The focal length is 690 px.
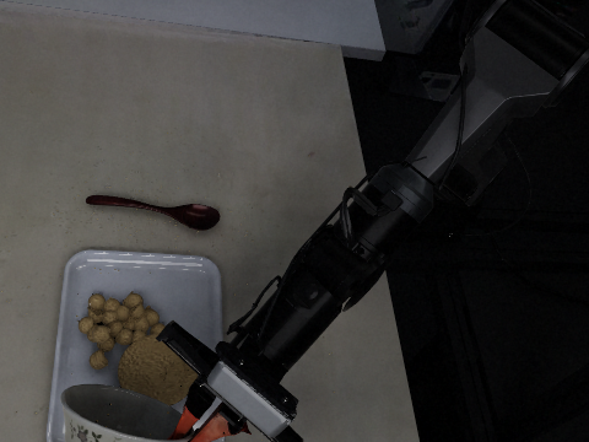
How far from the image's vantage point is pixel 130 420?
2.234 ft

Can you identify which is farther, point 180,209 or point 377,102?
point 377,102

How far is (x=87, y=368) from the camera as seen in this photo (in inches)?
30.69

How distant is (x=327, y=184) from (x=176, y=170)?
221 millimetres

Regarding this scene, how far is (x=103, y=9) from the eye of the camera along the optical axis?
110.2 centimetres

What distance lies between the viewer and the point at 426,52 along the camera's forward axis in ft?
7.750

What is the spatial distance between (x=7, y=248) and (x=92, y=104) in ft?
0.867

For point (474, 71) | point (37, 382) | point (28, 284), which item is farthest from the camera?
point (28, 284)

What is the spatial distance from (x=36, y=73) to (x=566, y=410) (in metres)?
0.833

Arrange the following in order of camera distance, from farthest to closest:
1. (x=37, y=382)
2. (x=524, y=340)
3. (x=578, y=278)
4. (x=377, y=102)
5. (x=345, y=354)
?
(x=377, y=102) → (x=578, y=278) → (x=524, y=340) → (x=345, y=354) → (x=37, y=382)

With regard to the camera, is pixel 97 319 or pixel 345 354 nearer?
pixel 97 319

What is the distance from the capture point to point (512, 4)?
0.590 m

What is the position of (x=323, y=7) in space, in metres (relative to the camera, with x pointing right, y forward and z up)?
(0.051, 1.247, 0.383)

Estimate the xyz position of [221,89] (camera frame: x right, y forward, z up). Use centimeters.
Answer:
(-11.4, 107.5, 20.6)

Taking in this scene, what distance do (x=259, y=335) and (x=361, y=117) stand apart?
1.660 m

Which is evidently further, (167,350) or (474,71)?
(167,350)

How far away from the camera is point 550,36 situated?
581 millimetres

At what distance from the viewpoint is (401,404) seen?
855 mm

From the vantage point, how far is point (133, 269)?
86.3 centimetres

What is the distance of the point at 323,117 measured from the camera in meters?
1.093

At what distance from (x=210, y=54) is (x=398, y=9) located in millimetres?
1213

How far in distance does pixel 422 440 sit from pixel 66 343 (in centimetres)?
82.4

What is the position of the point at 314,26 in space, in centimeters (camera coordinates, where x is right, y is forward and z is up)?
(3.5, 121.2, 34.0)
